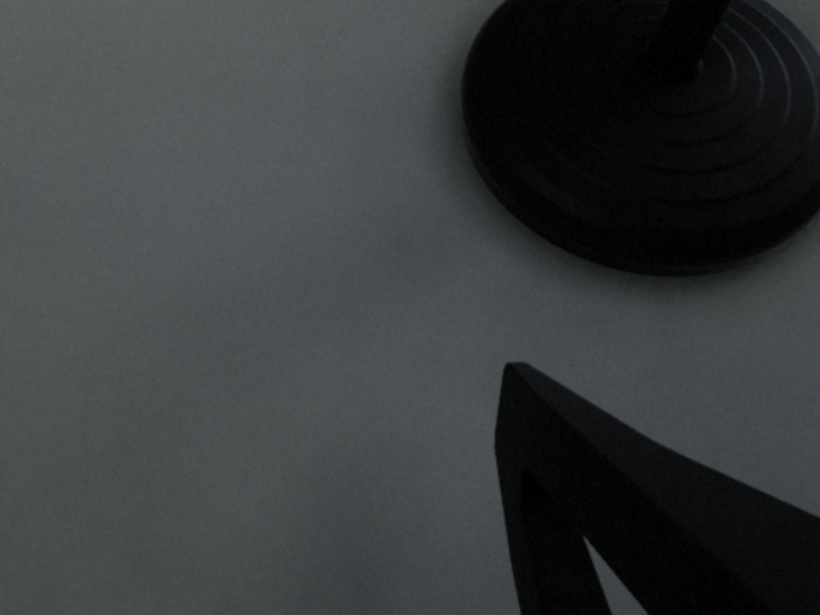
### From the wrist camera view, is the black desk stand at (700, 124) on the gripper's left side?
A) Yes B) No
B

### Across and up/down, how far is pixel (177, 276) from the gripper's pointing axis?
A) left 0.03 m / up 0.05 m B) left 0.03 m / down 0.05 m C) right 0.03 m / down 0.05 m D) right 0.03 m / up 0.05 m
B

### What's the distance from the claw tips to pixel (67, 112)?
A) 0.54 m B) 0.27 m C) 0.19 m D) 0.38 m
C

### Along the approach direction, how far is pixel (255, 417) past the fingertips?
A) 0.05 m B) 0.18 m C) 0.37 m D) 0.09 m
D

